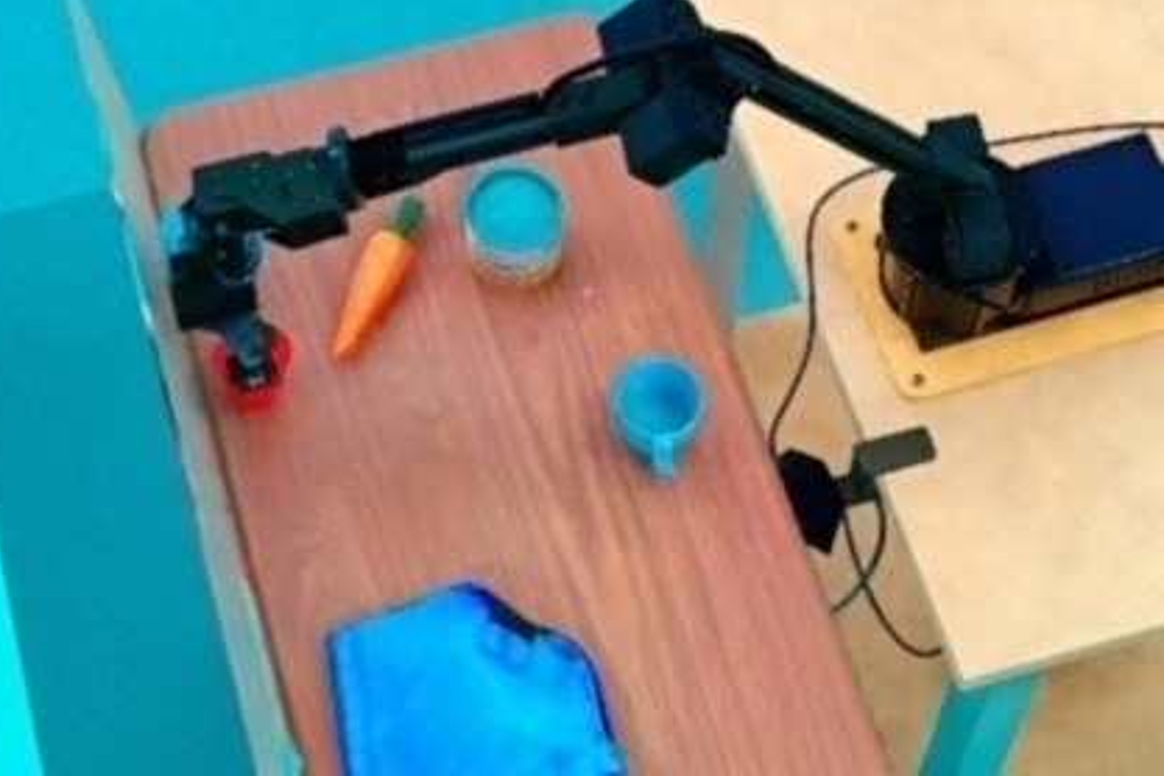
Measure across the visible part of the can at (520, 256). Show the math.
Real span ≈ 5.9 cm
Endpoints: (469, 256), (560, 256)
Apparent span = 560 − 469 = 91 px
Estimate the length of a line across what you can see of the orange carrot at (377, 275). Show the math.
Real span ≈ 12.3 cm
Endpoints: (335, 360), (416, 198)
Apparent span = √((416 − 335)² + (360 − 198)²) = 181 px
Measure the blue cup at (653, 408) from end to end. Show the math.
Real span ≈ 6.0 cm
Endpoints: (633, 449), (676, 363)
Apparent span = √((676 − 633)² + (449 − 363)²) = 96 px
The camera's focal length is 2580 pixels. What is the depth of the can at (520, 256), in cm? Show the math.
Distance = focal length × real span ÷ apparent span = 2580 × 5.9 ÷ 91 = 167.3 cm
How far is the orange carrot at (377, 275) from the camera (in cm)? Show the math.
Distance = focal length × real span ÷ apparent span = 2580 × 12.3 ÷ 181 = 175.3 cm
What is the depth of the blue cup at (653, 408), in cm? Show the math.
Distance = focal length × real span ÷ apparent span = 2580 × 6.0 ÷ 96 = 161.2 cm
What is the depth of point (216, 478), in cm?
160.2
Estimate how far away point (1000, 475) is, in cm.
162.1
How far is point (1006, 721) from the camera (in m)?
1.676
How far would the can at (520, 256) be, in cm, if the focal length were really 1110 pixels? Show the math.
Distance = focal length × real span ÷ apparent span = 1110 × 5.9 ÷ 91 = 72.0 cm
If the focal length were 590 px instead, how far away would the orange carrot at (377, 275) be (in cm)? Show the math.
Distance = focal length × real span ÷ apparent span = 590 × 12.3 ÷ 181 = 40.1 cm
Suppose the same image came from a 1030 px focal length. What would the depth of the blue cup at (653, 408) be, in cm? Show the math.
Distance = focal length × real span ÷ apparent span = 1030 × 6.0 ÷ 96 = 64.4 cm
